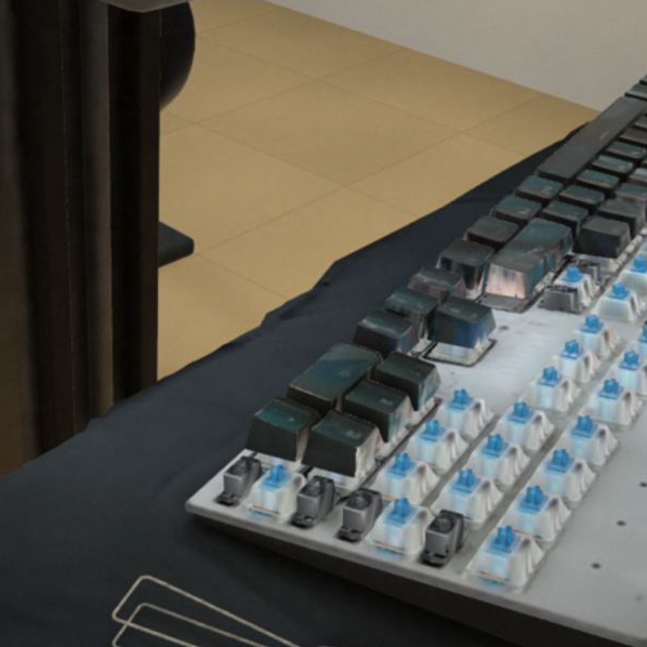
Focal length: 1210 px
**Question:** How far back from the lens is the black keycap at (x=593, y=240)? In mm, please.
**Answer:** 447

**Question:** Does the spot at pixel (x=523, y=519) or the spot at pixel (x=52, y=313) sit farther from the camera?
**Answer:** spot at pixel (x=52, y=313)

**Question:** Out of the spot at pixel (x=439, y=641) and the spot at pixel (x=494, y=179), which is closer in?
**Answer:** spot at pixel (x=439, y=641)

